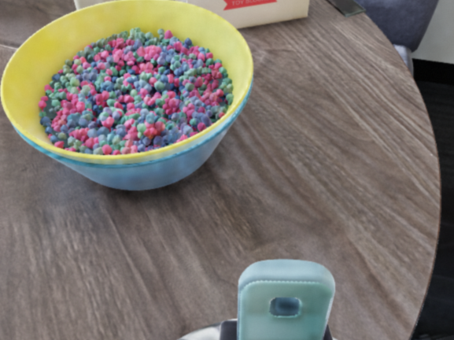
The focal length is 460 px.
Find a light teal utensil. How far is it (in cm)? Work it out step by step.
Position in the image: (277, 324)
Endpoints: (237, 312), (328, 315)
Span in the image = sqrt((328 - 237)^2 + (315 - 312)^2) = 91 px
True span: about 2.1 cm
Depth = focal length * true span / span in the image = 460 * 2.1 / 91 = 10.6 cm
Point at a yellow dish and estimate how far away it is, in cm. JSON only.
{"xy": [90, 26], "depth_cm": 37.6}
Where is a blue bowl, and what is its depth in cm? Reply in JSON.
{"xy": [164, 175], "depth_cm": 31.5}
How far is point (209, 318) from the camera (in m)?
0.288
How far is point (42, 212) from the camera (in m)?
0.338
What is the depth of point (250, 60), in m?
0.329
